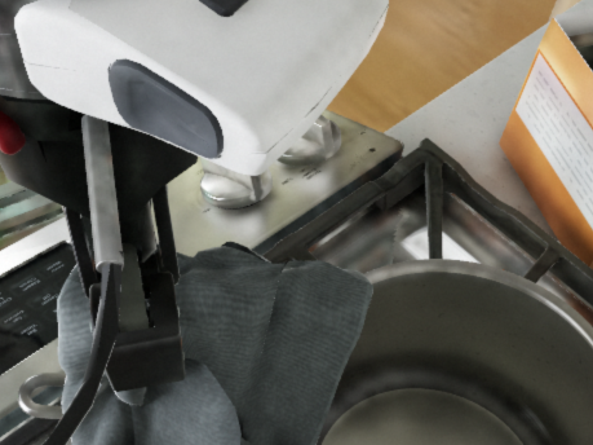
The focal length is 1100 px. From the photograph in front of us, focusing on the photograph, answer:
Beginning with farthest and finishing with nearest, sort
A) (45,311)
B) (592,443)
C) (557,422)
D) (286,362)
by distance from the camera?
(45,311)
(557,422)
(592,443)
(286,362)

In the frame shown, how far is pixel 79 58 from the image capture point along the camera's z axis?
0.875ft

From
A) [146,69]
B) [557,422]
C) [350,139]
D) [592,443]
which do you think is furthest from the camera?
[350,139]

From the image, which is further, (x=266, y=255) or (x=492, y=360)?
(x=266, y=255)

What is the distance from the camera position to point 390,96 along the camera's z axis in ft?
7.156

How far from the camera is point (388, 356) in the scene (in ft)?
2.163

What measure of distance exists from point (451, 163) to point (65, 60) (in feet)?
1.824

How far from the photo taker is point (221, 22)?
26.5cm

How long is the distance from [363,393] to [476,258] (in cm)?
18.2

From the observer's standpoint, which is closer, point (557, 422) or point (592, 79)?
point (557, 422)

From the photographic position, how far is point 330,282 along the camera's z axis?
0.473 meters

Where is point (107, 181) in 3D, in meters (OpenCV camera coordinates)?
(-0.050, -0.011, 0.289)

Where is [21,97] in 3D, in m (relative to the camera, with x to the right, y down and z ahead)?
(-0.072, -0.033, 0.287)

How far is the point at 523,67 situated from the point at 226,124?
71.3cm

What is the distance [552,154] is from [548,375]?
23.3 cm

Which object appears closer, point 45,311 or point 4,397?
point 4,397

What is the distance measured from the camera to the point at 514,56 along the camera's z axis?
0.941m

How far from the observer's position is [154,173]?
0.334m

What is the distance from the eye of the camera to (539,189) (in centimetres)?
83.3

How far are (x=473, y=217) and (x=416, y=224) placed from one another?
4.2 cm

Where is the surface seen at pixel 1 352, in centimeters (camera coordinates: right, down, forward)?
(-18.7, 8.2, 68.8)

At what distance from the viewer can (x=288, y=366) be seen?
466 millimetres
